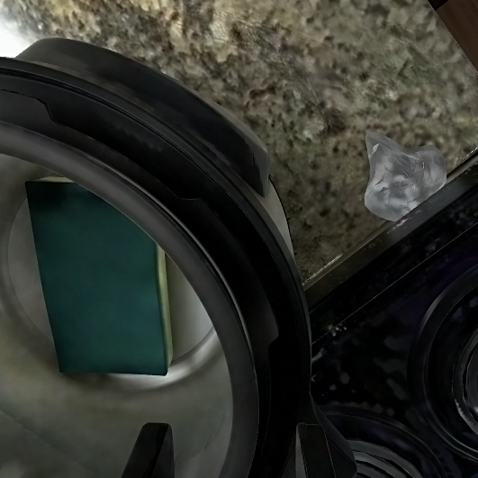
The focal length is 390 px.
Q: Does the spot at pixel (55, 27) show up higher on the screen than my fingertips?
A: Yes.
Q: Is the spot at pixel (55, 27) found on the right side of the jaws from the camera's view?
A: No.
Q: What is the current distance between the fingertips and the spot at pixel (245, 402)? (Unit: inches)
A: About 0.9 inches.
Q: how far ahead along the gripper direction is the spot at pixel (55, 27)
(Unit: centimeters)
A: Around 23.5 centimeters forward.
